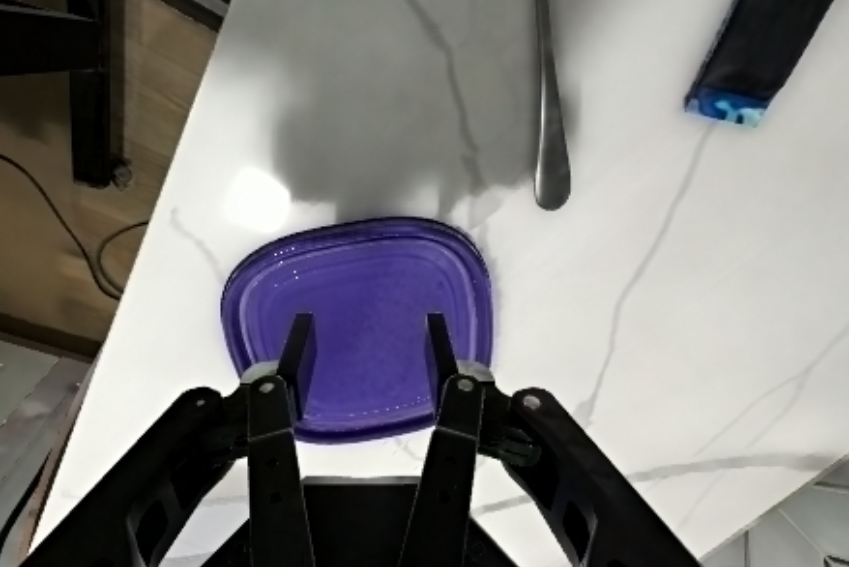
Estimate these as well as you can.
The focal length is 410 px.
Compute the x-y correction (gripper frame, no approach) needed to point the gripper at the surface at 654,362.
Move the gripper 8 inches right and 4 inches down.
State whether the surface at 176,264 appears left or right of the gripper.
Left, no doubt.
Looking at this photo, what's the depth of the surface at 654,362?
12 inches, roughly.
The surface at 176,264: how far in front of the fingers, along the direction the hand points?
3 inches along the approach axis.
